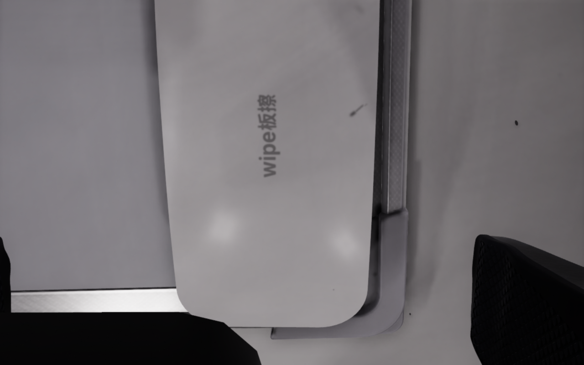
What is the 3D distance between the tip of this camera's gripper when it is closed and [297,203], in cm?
4.1

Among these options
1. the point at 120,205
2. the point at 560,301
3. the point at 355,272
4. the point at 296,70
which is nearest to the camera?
the point at 560,301

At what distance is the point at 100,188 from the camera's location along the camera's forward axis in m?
0.192

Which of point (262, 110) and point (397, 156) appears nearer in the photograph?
point (262, 110)

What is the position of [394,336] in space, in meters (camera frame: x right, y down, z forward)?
(0.041, 0.062, 0.225)

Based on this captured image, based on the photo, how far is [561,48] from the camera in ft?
0.627

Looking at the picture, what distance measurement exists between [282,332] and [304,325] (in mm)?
24

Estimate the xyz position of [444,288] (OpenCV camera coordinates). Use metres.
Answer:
(0.059, 0.041, 0.219)

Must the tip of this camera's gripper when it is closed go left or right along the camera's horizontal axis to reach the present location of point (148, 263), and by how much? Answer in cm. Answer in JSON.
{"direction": "left", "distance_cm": 4.0}

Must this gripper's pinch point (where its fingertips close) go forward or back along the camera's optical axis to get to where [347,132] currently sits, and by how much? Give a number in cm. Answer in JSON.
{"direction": "forward", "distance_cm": 3.0}

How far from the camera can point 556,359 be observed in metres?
0.085

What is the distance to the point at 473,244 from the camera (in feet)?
0.698

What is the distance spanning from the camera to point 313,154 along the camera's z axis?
0.156m

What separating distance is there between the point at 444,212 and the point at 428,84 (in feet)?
0.159

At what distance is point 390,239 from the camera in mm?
191

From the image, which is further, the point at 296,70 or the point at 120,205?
the point at 120,205

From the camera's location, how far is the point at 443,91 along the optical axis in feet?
0.642

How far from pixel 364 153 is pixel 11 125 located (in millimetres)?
117

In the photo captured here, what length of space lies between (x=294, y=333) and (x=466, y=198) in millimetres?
80

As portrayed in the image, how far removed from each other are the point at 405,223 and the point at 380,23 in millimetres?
66

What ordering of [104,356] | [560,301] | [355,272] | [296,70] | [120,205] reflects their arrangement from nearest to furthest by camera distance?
[104,356] → [560,301] → [296,70] → [355,272] → [120,205]

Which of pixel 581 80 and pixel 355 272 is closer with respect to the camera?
pixel 355 272

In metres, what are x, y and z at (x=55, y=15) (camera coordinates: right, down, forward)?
(-0.074, -0.052, 0.175)

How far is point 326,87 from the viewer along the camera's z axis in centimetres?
15.1

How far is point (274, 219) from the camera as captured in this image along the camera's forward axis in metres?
0.162

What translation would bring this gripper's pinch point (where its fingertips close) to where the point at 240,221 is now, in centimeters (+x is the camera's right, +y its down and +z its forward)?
(-0.4, -0.9, 3.8)

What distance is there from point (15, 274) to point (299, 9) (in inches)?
5.52
